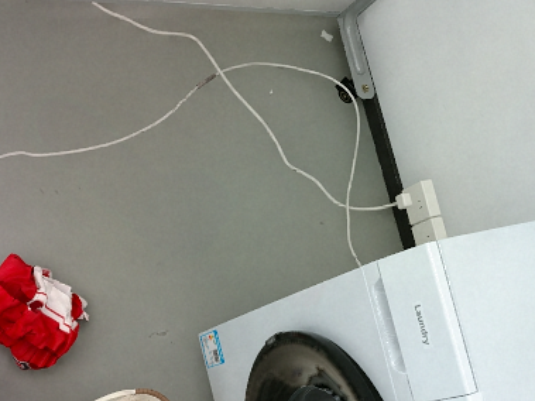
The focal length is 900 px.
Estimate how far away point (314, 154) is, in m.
2.10
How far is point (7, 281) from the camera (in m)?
1.60
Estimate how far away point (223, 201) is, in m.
1.96
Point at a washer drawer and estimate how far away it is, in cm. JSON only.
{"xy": [431, 362], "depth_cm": 118.2}
